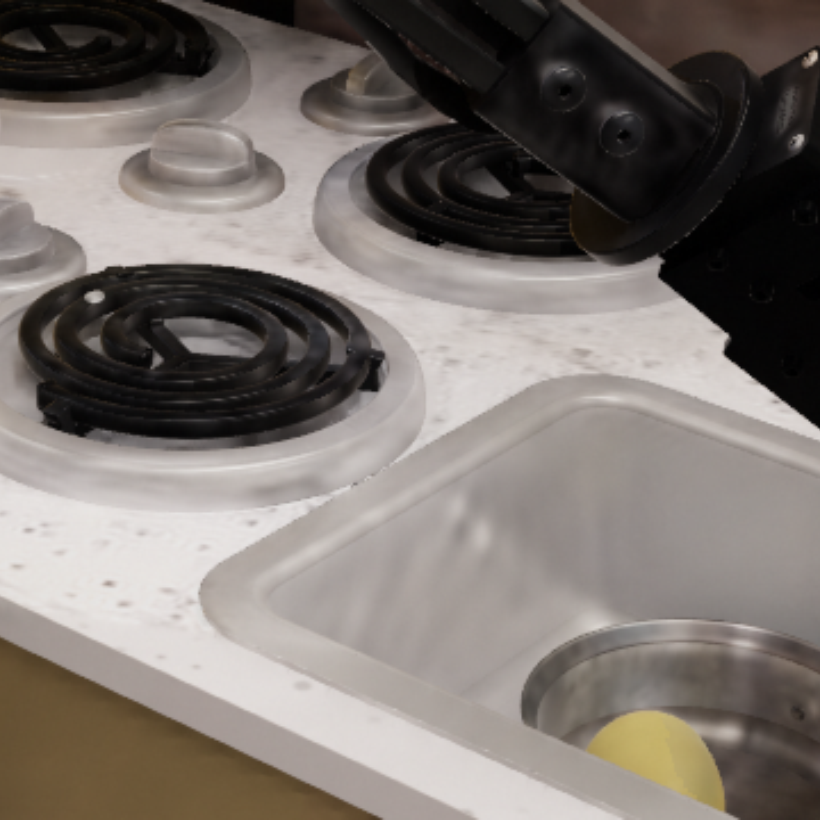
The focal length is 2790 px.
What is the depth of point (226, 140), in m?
0.91
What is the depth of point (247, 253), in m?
0.87
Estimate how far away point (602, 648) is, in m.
0.74
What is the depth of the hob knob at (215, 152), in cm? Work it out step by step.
Physical span ≈ 3.5 cm
Opposite edges: (150, 152), (255, 152)
Apparent span = 255 − 150 = 105 px
Depth = focal length × physical span / apparent span = 2790 × 3.5 / 105 = 93.0 cm
